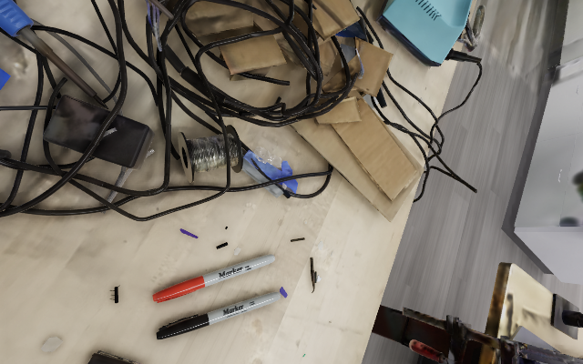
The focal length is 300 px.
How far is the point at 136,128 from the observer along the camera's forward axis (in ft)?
0.905

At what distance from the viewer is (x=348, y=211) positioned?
1.400 feet

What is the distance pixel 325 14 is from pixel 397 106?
0.202 m

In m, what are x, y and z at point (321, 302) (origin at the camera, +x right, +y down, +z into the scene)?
(0.039, 0.157, 0.386)

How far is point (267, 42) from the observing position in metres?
0.353

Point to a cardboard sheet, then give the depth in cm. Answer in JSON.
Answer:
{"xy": [392, 168], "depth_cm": 42.8}

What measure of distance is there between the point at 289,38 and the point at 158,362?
0.373 m

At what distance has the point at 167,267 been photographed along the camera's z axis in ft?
1.026

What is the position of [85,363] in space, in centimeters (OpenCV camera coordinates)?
(-18.9, 16.6, 27.1)

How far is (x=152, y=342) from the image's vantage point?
29.7 cm

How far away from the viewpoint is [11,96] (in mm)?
276

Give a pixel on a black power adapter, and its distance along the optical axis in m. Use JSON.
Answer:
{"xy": [79, 120], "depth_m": 0.264}

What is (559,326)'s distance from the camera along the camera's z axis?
0.639 m

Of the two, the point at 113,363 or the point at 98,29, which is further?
the point at 98,29

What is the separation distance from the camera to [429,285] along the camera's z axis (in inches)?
68.85

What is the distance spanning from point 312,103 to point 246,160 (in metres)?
0.106

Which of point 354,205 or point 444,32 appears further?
point 444,32

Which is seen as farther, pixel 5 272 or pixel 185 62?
pixel 185 62

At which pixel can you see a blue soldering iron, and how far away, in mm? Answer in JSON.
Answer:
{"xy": [11, 11], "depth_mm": 248}

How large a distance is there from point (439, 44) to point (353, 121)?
0.780 ft
